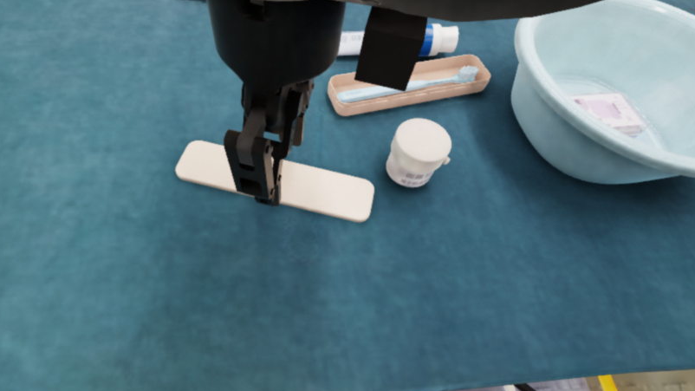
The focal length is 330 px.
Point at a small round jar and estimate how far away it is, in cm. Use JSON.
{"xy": [412, 180], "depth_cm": 33.6}
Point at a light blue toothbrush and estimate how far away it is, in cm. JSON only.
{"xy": [355, 95], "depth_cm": 39.2}
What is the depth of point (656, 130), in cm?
40.5
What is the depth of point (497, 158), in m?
0.376
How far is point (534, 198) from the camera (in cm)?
35.4
